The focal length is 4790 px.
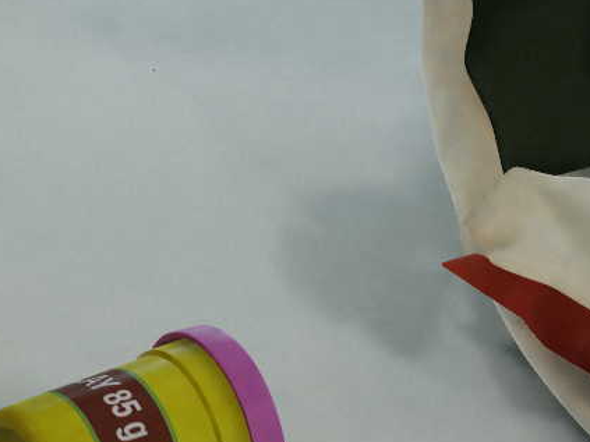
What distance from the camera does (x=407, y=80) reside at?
1289mm

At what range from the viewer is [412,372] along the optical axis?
1.16 m

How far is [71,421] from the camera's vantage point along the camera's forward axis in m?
1.05

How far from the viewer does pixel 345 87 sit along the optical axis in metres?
1.29

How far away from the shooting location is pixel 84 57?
4.330 ft

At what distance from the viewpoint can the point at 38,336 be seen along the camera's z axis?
3.898 feet

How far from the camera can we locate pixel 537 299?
1121 mm

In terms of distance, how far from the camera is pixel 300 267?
1.21m

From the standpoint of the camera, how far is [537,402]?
3.730 ft
